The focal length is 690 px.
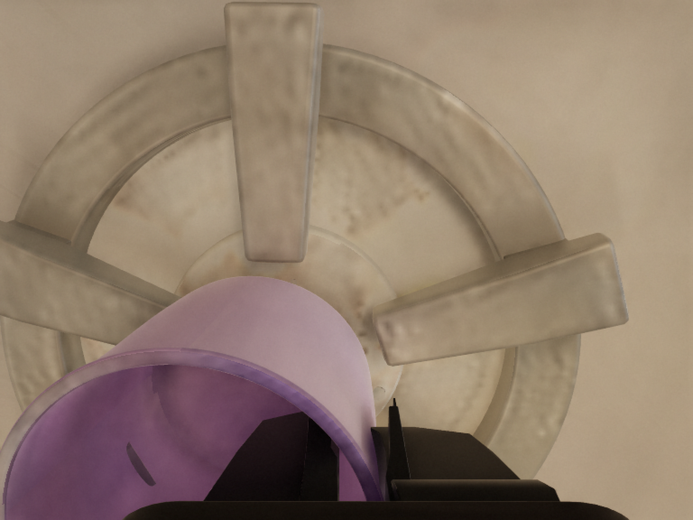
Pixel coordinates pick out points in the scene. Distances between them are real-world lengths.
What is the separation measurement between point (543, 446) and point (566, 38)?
0.293 ft

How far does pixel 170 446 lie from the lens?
0.134 meters

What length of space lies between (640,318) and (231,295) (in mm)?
98

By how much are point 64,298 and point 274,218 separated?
1.81 inches

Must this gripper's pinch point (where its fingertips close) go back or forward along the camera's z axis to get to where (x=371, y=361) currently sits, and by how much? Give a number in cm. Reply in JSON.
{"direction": "forward", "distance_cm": 4.6}

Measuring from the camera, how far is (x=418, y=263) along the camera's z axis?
15.5cm

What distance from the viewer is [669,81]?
5.69 inches

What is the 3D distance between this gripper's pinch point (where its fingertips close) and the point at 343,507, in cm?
7.3

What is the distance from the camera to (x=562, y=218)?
0.502 ft

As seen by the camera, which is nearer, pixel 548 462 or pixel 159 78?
pixel 159 78

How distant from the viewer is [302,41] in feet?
0.405

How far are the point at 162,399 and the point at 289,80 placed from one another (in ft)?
0.215

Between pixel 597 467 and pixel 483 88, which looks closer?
pixel 483 88

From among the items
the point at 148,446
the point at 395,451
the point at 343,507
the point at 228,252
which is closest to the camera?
the point at 343,507

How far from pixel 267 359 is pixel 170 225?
79mm

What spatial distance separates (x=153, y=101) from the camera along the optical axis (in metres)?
0.142

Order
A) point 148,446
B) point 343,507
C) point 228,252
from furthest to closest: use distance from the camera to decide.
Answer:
1. point 228,252
2. point 148,446
3. point 343,507

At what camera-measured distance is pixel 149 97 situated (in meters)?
0.142

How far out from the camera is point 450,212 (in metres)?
0.153

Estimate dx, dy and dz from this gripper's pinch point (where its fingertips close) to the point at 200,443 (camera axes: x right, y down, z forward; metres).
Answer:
(-0.031, 0.006, 0.031)

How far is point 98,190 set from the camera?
147 mm

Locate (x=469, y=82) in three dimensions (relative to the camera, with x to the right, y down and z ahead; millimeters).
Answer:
(26, -38, 147)

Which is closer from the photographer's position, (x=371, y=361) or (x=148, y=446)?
(x=148, y=446)

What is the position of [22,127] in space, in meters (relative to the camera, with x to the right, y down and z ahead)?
(-0.073, -0.030, 0.155)

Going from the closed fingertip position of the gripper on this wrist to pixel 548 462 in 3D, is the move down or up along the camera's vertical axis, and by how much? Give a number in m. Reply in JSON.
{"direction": "down", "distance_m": 0.018}

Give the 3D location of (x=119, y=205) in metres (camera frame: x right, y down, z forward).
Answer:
(-0.052, -0.012, 0.157)
